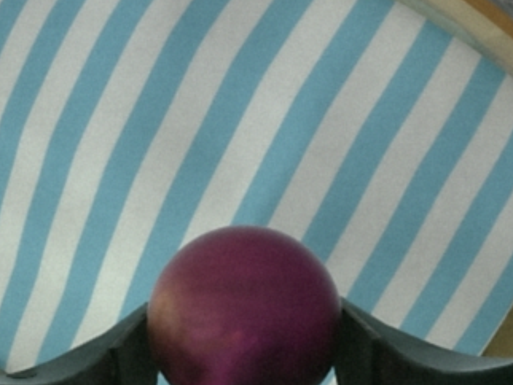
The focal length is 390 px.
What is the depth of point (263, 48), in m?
0.19
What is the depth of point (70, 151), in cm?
20.5
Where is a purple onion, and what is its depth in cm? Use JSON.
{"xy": [223, 328], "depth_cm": 10.1}
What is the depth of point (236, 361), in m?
0.10
